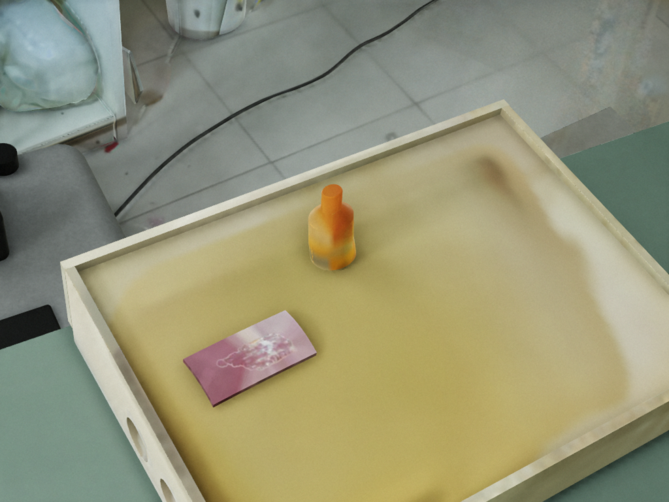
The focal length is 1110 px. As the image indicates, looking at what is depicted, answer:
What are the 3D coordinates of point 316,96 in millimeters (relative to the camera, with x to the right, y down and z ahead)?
(-32, -277, 1990)

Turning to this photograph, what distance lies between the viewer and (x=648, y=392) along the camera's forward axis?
610mm

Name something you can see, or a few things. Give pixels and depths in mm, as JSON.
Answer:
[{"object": "long black cord", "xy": [181, 150], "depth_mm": 1859}, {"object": "pink rectangular slab", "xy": [272, 348], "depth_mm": 594}, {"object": "small orange bottle", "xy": [338, 231], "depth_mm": 608}]

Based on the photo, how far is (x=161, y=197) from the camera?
1.804 metres

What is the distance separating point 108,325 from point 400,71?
152.2 centimetres

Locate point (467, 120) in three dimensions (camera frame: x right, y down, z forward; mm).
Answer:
(86, -84, 718)

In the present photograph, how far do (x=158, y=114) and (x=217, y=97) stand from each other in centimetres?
11.1

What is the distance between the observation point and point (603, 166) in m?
0.805

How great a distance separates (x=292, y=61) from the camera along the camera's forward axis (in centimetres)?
204.0

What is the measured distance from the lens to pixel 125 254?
0.630 m

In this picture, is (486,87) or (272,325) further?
(486,87)

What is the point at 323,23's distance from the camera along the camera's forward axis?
83.26 inches

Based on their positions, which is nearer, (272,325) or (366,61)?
(272,325)

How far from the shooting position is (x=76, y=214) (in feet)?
4.981

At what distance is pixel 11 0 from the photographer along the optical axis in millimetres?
1714

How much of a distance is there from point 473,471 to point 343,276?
13.7 centimetres

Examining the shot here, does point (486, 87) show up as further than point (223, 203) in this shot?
Yes

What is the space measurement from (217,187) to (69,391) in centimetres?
120.4
